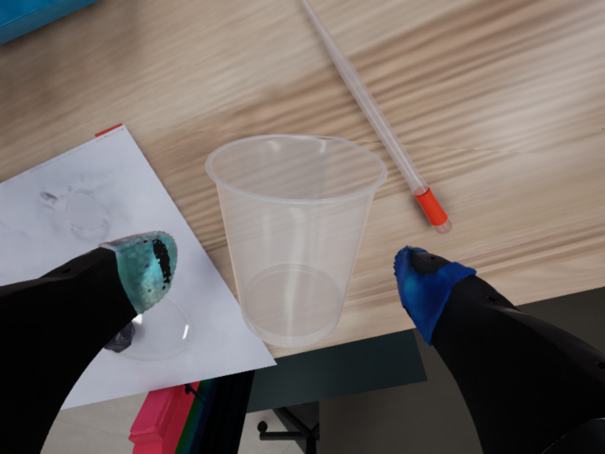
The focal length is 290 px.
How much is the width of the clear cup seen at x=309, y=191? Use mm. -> Maybe 62 mm.
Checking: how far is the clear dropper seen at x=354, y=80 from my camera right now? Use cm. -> I'd say 13.7 cm.
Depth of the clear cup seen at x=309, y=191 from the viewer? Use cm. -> I'd estimate 17.2 cm.
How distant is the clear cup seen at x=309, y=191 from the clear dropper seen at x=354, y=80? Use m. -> ~0.063 m
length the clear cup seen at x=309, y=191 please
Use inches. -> Around 4.2 in, longest side.
